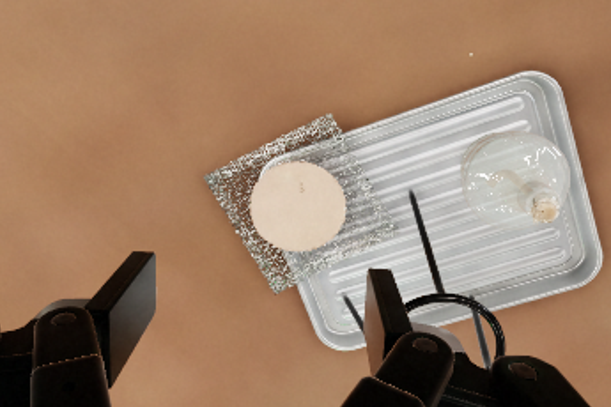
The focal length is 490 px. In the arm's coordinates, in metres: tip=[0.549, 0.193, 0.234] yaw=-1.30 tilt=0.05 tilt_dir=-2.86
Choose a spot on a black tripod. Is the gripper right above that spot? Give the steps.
Black tripod: pixel (502, 349)
Spot straight below the gripper: (296, 118)
Gap right in the picture ≈ 0.143 m
Gap up in the picture ≈ -0.119 m
Picture right, in the arm's axes = (cos(yaw), sin(yaw)) = (cos(-1.30), sin(-1.30)) = (0.267, -0.964)
Picture up, in the arm's axes = (-sin(yaw), cos(yaw)) = (0.964, 0.267)
Move = gap right × picture right + gap up × picture up = 0.143 × (0.267, -0.964) + (-0.119) × (0.964, 0.267) = (-0.077, -0.170) m
Target = tip + move = (0.549, 0.193) + (-0.077, -0.170) = (0.472, 0.023) m
Distance to move = √((-0.077)² + (-0.170)²) = 0.187 m
Lined up (within 0.02 m)? 0.187 ≥ 0.02, so no
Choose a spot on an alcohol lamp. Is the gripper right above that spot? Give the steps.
Alcohol lamp: pixel (532, 195)
Spot straight below the gripper: (296, 118)
Gap right in the picture ≈ 0.162 m
Gap up in the picture ≈ -0.025 m
Picture right, in the arm's axes = (cos(yaw), sin(yaw)) = (cos(-1.30), sin(-1.30)) = (0.267, -0.964)
Picture up, in the arm's axes = (-sin(yaw), cos(yaw)) = (0.964, 0.267)
Move = gap right × picture right + gap up × picture up = 0.162 × (0.267, -0.964) + (-0.025) × (0.964, 0.267) = (0.019, -0.163) m
Target = tip + move = (0.549, 0.193) + (0.019, -0.163) = (0.568, 0.030) m
Distance to move = √(0.019² + (-0.163)²) = 0.164 m
Lined up (within 0.02 m)? 0.164 ≥ 0.02, so no
